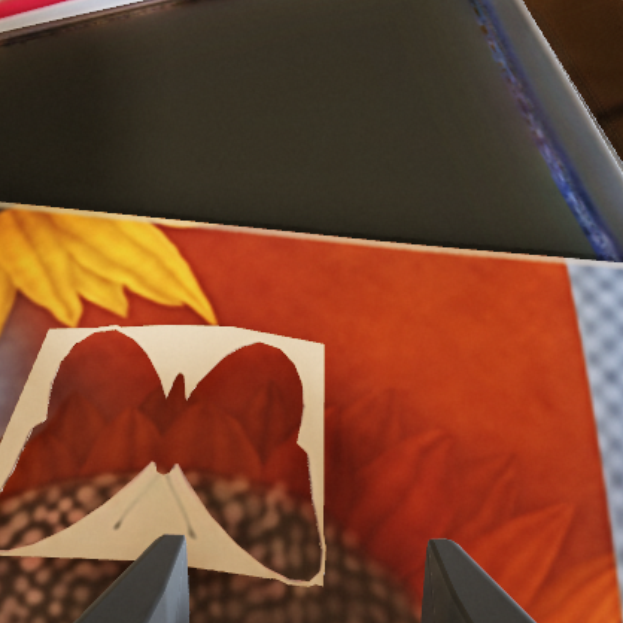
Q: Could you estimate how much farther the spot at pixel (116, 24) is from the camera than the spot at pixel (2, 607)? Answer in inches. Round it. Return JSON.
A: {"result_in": 3}
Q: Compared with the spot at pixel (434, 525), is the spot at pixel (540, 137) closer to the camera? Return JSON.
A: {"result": false}
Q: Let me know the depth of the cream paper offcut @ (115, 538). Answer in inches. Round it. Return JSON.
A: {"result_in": 6}
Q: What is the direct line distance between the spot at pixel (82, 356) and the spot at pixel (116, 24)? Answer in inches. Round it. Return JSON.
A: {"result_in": 4}
